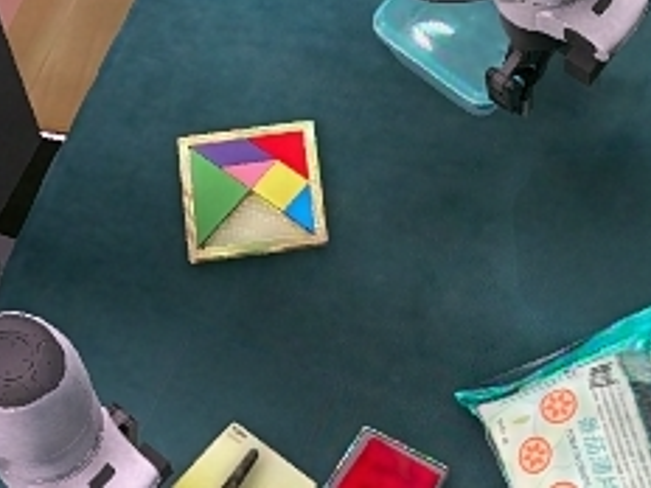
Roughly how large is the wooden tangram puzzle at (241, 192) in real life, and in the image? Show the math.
Real span ≈ 11.9 cm
Opposite edges: (183, 200), (319, 183)
Span in the image = √((319 - 183)² + (200 - 183)²) = 137 px
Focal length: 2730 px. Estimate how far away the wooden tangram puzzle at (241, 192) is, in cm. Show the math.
Depth = focal length × real span / span in the image = 2730 × 11.9 / 137 = 237.1 cm
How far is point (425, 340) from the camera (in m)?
2.323
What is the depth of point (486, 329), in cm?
233.0
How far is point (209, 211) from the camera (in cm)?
236.4
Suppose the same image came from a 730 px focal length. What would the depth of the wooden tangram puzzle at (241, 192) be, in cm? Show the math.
Depth = focal length × real span / span in the image = 730 × 11.9 / 137 = 63.4 cm
